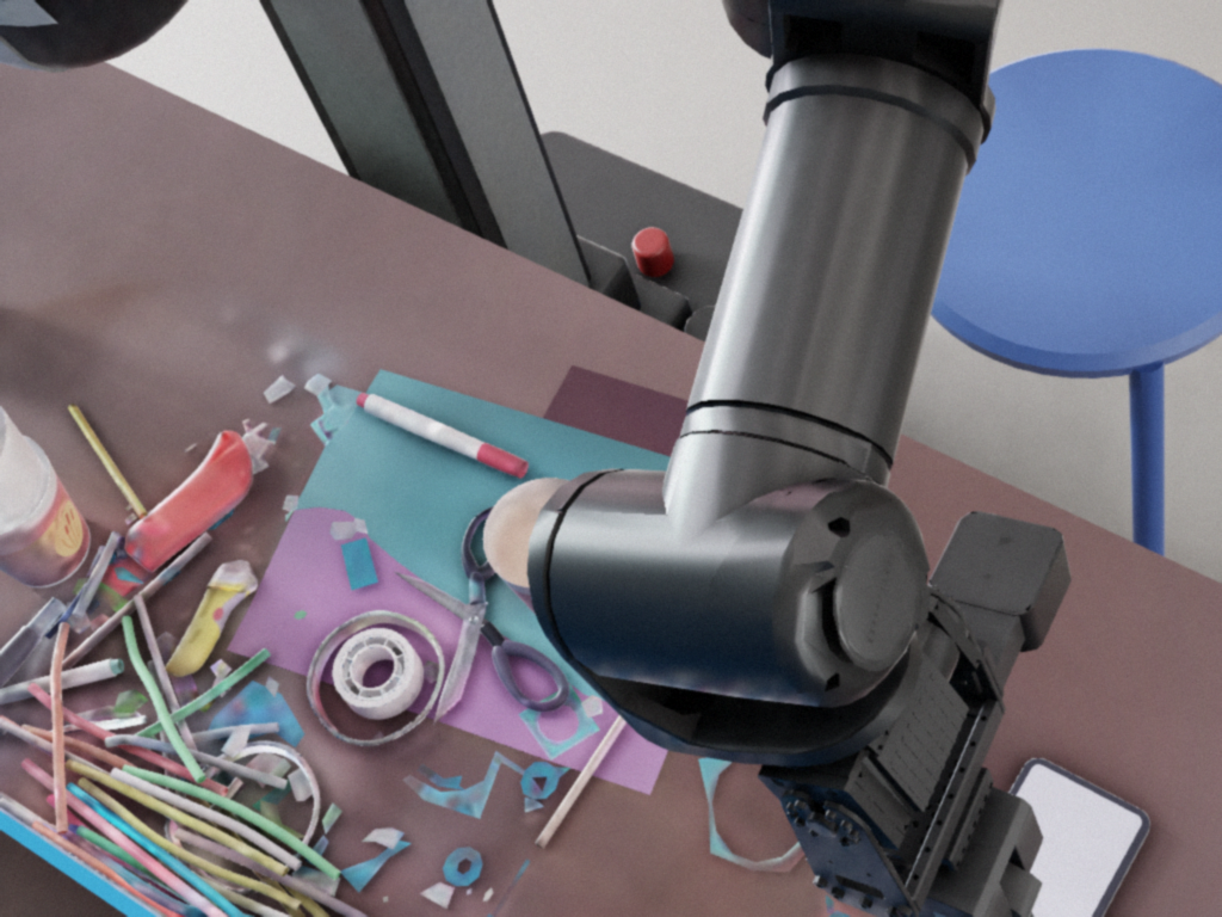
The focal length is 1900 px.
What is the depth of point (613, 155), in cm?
189.9
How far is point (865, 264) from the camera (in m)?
0.646
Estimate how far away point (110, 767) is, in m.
1.177
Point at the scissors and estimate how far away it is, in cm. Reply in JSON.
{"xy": [468, 638], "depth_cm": 116.5}
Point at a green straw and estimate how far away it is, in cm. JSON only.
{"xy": [260, 819], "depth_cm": 112.0}
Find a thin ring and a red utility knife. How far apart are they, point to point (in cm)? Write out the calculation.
Thin ring: at (384, 617), depth ≈ 118.1 cm
Red utility knife: at (190, 508), depth ≈ 122.9 cm
Difference across the image ≈ 14.8 cm
Depth difference = 122.9 - 118.1 = 4.8 cm
Total distance = sqrt(difference across the image^2 + depth difference^2) = sqrt(14.8^2 + 4.8^2) = 15.6 cm
